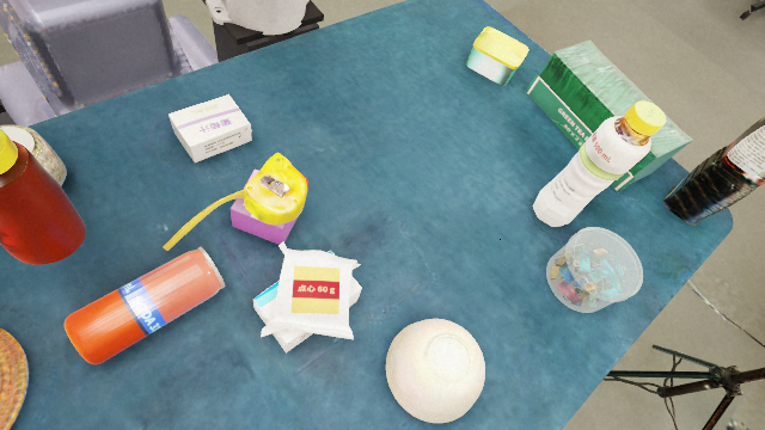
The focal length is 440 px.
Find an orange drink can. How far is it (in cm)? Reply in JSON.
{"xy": [120, 331], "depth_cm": 43.1}
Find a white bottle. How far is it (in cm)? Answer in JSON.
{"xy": [605, 149], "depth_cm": 53.0}
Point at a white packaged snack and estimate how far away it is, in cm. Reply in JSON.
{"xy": [323, 296], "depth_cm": 47.2}
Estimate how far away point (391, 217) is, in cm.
61.9
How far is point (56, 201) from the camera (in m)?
0.38
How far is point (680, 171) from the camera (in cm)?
79.2
